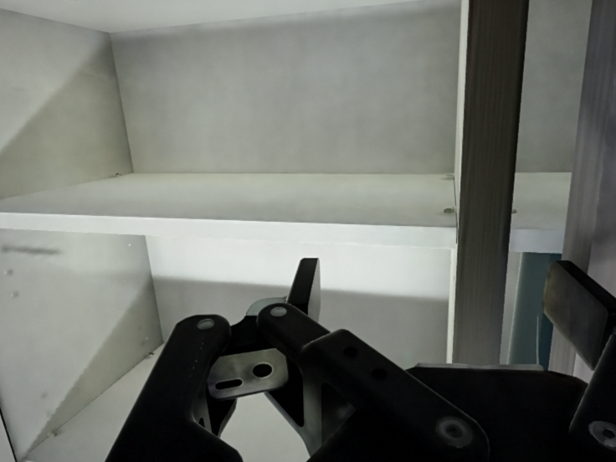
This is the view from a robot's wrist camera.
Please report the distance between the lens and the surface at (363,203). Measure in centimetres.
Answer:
Around 41.9 centimetres
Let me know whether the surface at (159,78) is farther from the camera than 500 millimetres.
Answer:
Yes
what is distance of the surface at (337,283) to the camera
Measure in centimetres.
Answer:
Around 70.2 centimetres
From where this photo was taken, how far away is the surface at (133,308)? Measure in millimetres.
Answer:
Around 789 millimetres
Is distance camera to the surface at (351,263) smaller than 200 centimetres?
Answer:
Yes
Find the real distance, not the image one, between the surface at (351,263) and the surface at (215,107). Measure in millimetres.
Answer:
Around 341 millimetres
